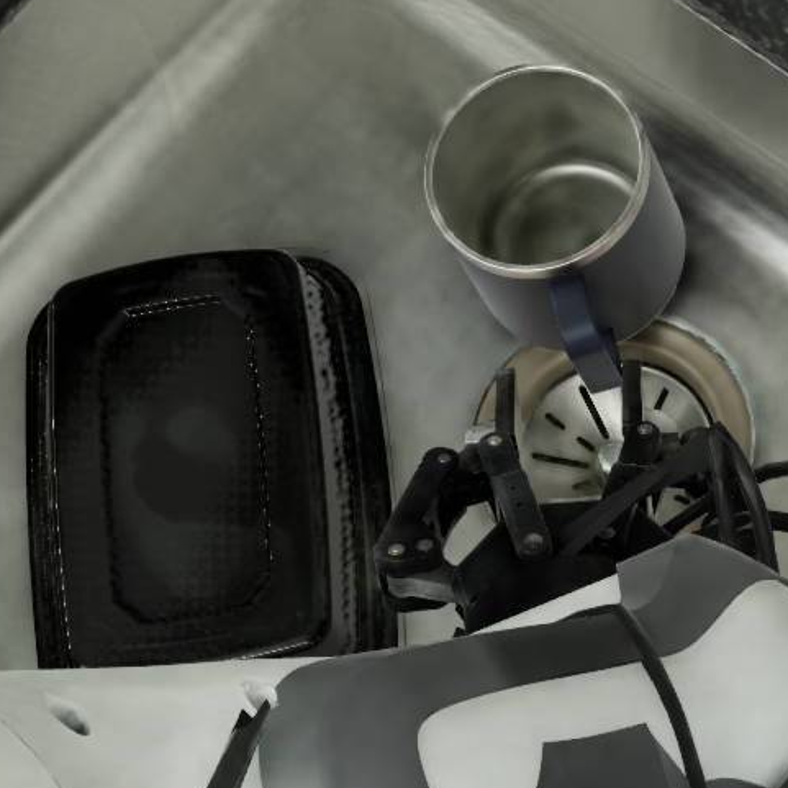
Give me a length estimate for the dark blue cup @ <510, 176>. Give it in m. Just the number.
=> 0.13
How broad is the dark blue cup @ <510, 176>, in m? Just the number.
=> 0.09
